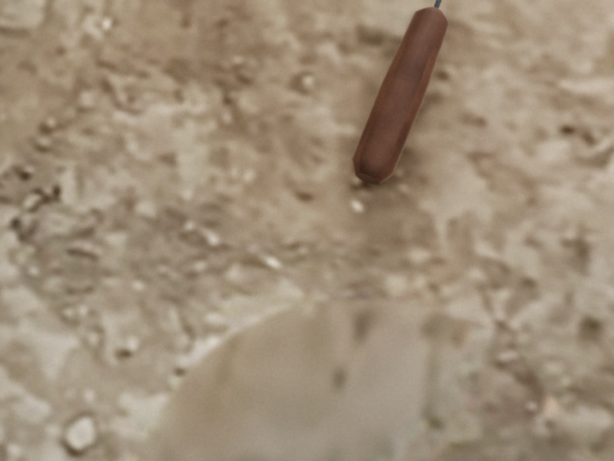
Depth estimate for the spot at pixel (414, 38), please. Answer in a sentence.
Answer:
It's 10.2 inches away.
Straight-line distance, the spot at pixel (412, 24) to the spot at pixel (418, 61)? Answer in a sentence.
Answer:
It's about 0.7 inches.
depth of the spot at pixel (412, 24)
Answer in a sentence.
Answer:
It's about 10.3 inches away.
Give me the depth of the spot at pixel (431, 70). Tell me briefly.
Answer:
10.2 inches, roughly.
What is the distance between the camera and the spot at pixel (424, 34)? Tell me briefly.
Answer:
Roughly 10.1 inches from the viewpoint.
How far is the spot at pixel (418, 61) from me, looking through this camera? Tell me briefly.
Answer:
Around 10.0 inches.
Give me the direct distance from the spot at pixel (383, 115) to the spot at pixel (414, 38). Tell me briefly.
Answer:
Best guess: 1.3 inches.
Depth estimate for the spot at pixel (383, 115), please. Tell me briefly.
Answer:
Roughly 9.9 inches from the viewpoint.
